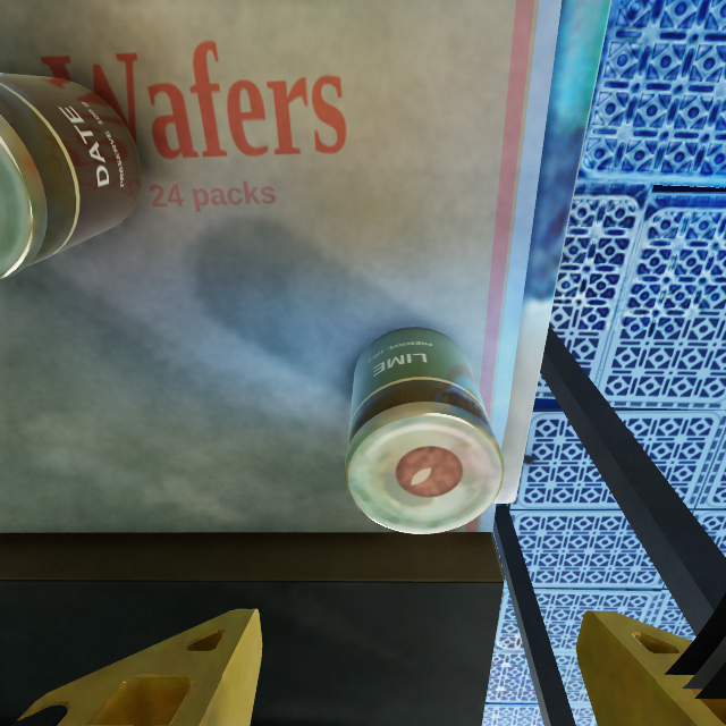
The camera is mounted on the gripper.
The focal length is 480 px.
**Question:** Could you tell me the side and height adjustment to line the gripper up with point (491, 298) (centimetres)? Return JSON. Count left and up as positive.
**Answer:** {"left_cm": -3.8, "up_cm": 3.7}

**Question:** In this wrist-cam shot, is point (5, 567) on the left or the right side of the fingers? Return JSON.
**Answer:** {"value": "left"}

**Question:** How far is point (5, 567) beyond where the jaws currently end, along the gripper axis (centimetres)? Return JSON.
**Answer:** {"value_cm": 11.1}

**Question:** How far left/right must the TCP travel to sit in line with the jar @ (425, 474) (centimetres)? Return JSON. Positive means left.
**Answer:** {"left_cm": -0.8}

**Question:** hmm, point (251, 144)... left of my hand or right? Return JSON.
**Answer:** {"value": "left"}

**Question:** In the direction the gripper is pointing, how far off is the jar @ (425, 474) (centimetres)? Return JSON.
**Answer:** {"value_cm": 5.2}

